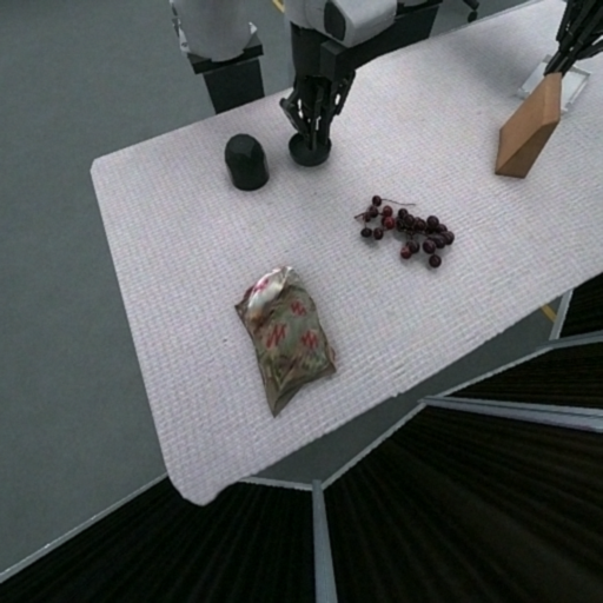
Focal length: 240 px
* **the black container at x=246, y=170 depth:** 40.4 centimeters
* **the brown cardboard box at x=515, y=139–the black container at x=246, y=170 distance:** 45.9 centimeters
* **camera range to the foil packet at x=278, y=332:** 32.5 centimeters
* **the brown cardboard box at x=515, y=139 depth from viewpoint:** 41.3 centimeters
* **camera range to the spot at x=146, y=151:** 48.6 centimeters
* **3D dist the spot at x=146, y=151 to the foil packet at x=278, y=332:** 47.1 centimeters
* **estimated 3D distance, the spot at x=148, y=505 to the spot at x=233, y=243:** 69.7 centimeters
